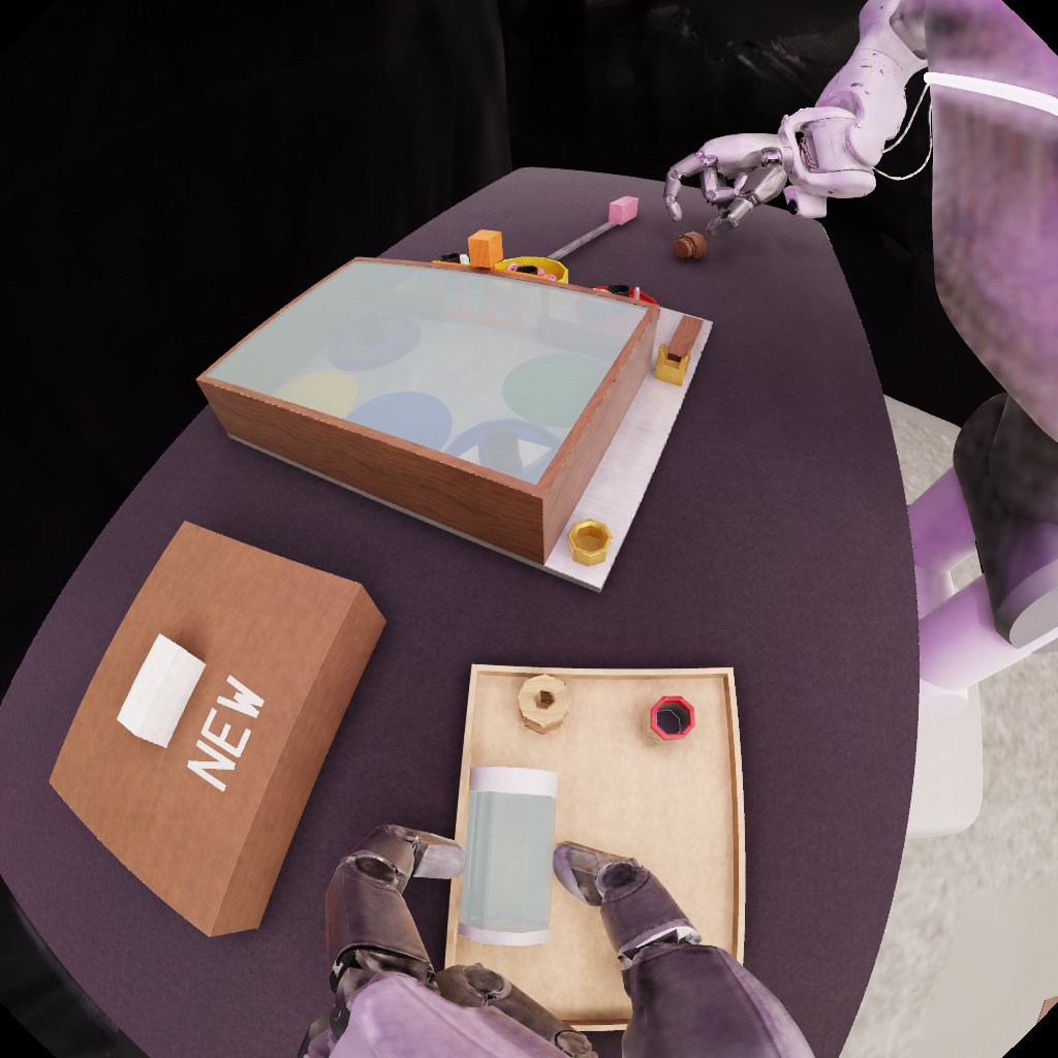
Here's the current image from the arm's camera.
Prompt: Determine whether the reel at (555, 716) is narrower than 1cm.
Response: no

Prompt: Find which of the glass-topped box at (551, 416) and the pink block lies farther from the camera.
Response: Between the glass-topped box at (551, 416) and the pink block, the one lying at greater depth is the pink block.

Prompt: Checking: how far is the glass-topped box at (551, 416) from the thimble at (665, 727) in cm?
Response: The distance separating the glass-topped box at (551, 416) and the thimble at (665, 727) is roughly 15.8cm.

